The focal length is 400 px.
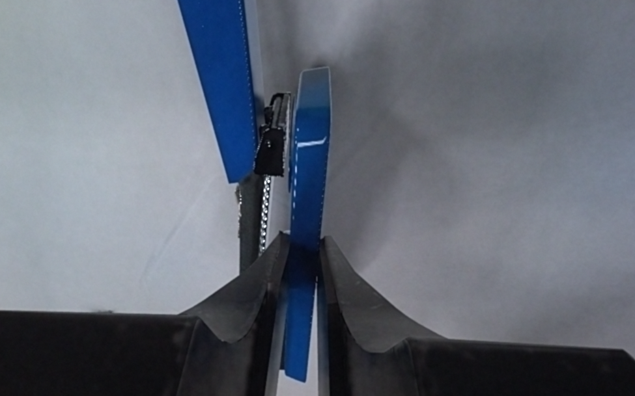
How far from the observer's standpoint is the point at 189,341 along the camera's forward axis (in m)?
0.031

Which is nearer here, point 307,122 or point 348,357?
point 348,357

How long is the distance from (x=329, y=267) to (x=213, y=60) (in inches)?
2.58

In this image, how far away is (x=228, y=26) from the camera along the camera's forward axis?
0.105 metres

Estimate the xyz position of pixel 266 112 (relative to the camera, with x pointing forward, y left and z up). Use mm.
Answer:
(139, 18, 30)

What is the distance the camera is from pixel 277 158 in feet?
0.412

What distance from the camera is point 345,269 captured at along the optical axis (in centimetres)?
10.7

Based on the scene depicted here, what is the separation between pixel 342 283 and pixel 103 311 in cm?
27.5

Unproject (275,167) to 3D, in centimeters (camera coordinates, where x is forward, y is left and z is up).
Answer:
(12.8, 1.4, 1.0)

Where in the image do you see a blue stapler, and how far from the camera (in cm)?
(241, 88), 11.5 cm

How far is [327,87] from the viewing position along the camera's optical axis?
12.4 centimetres

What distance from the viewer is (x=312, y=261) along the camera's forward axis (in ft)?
0.439

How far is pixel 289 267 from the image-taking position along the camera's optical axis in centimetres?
13.8

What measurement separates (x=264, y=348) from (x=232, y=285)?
17 millimetres

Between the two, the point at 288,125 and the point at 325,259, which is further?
the point at 288,125

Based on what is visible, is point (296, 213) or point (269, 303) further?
point (296, 213)

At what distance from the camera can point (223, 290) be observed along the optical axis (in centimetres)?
9.0

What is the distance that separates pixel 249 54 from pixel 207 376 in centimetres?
9.3
